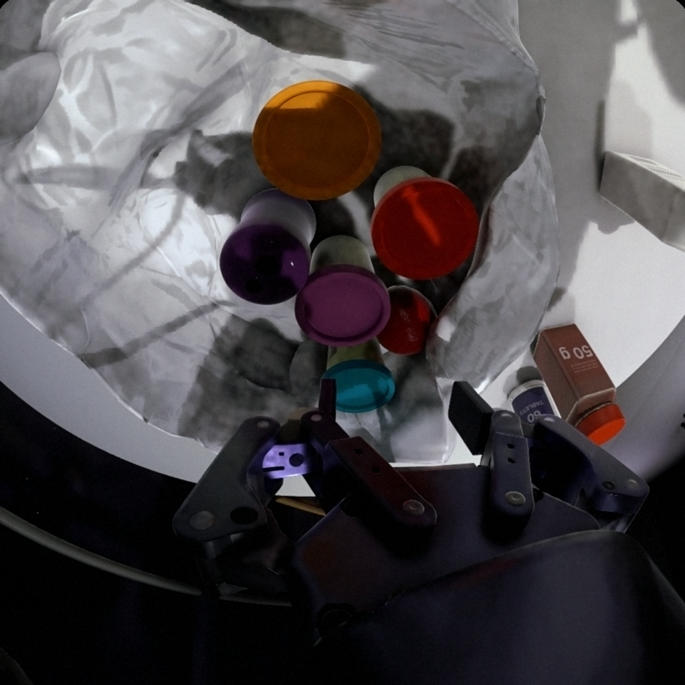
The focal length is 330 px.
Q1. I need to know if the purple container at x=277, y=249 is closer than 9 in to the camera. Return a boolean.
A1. true

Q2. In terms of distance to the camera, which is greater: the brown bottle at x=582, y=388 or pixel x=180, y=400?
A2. the brown bottle at x=582, y=388

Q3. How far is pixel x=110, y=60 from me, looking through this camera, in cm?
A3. roughly 7.6 cm

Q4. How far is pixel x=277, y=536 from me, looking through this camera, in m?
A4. roughly 0.069 m

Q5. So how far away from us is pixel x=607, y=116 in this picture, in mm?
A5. roughly 129 mm

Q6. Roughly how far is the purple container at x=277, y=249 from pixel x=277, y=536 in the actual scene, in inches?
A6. roughly 4.5 in

